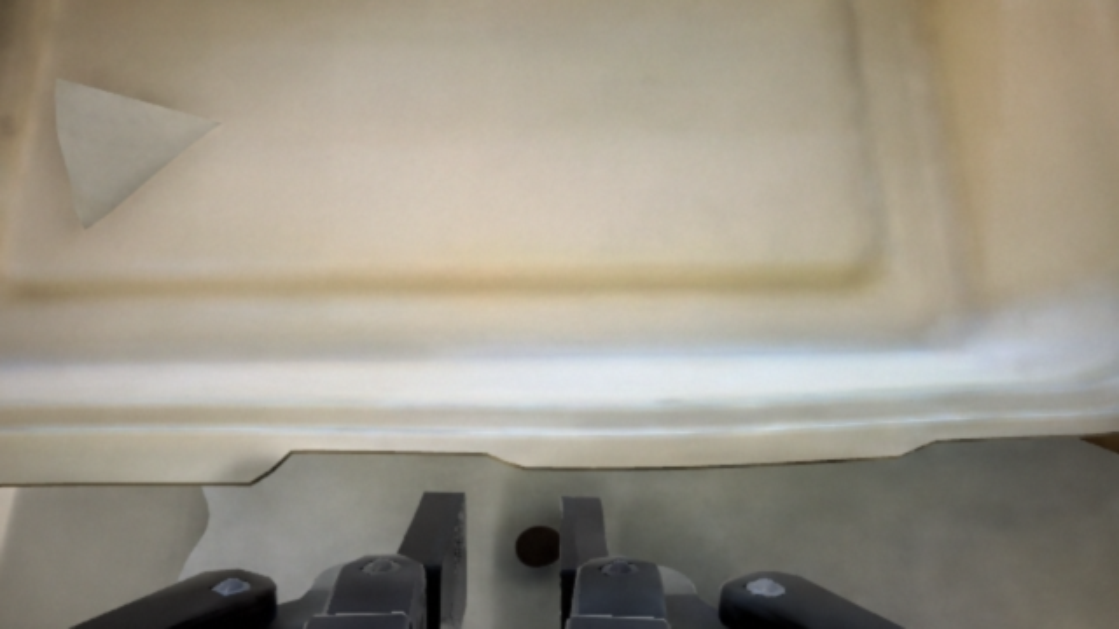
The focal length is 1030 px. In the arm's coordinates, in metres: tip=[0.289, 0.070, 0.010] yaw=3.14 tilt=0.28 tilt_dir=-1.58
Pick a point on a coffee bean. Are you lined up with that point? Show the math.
Coffee bean: at (542, 544)
Spot straight below the gripper: (517, 539)
Gap right in the picture ≈ 0.005 m
Gap up in the picture ≈ 0.000 m
Picture right, in the arm's axes = (cos(yaw), sin(yaw)) = (cos(3.14), sin(3.14)) = (-1.000, 0.002)
Picture up, in the arm's axes = (-sin(yaw), cos(yaw)) = (-0.002, -1.000)
Move = gap right × picture right + gap up × picture up = 0.005 × (-1.000, 0.002) + 0.000 × (-0.002, -1.000) = (-0.005, 0.000) m
Goal = tip + move = (0.289, 0.070) + (-0.005, 0.000) = (0.284, 0.070) m
Length of the move = √((-0.005)² + 0.000²) = 0.005 m
Lined up (within 0.02 m)? 0.005 < 0.02, so yes
